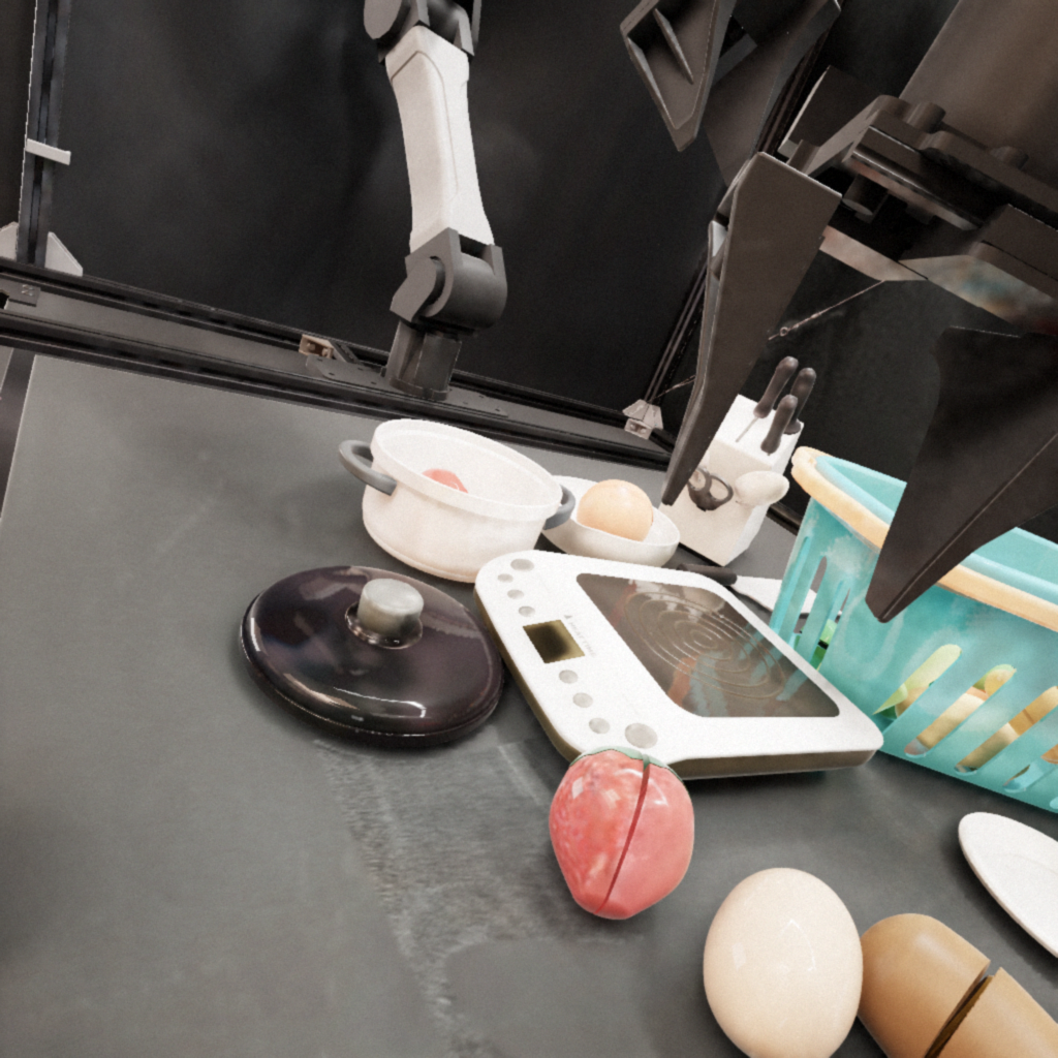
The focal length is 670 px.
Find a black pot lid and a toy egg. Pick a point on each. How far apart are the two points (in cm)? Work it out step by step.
Black pot lid: pixel (411, 659), depth ≈ 27.2 cm
Toy egg: pixel (795, 1006), depth ≈ 17.2 cm
Gap in the image plane ≈ 13.6 cm
Depth gap = 27.2 - 17.2 = 10.0 cm
Straight-line distance = √(gap in the image plane² + depth gap²) = √(13.6² + 10.0²) = 16.9 cm
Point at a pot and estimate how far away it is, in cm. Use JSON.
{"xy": [529, 495], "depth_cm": 43.3}
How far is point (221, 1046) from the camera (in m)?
0.15
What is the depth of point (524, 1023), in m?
0.18
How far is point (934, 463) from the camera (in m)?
0.19
